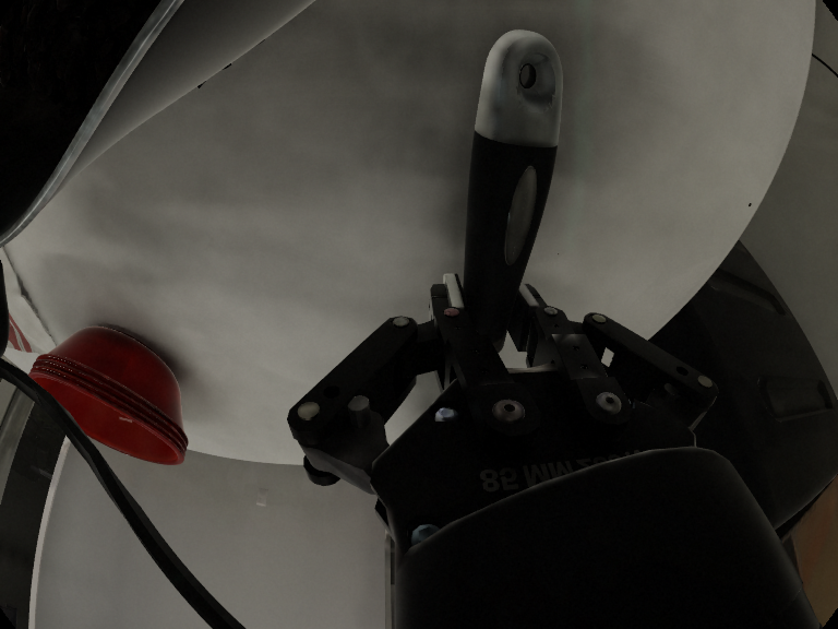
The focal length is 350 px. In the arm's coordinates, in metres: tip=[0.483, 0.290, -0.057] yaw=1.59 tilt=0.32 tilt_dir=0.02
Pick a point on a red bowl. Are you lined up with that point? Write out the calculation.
Red bowl: pixel (142, 375)
Spot straight below the gripper: (471, 261)
Gap right in the picture ≈ -0.235 m
Gap up in the picture ≈ -0.063 m
Picture right, in the arm's axes = (cos(yaw), sin(yaw)) = (cos(1.59), sin(1.59)) = (-0.019, 1.000)
Picture up, in the arm's axes = (-sin(yaw), cos(yaw)) = (-1.000, -0.019)
Move = gap right * picture right + gap up * picture up = -0.235 * (-0.019, 1.000) + (-0.063) * (-1.000, -0.019) = (0.067, -0.234) m
Target = tip + move = (0.483, 0.290) + (0.067, -0.234) = (0.550, 0.056) m
Length of the move = sqrt(0.067^2 + (-0.234)^2) = 0.243 m
Lined up (within 0.02 m)? 0.243 >= 0.02, so no
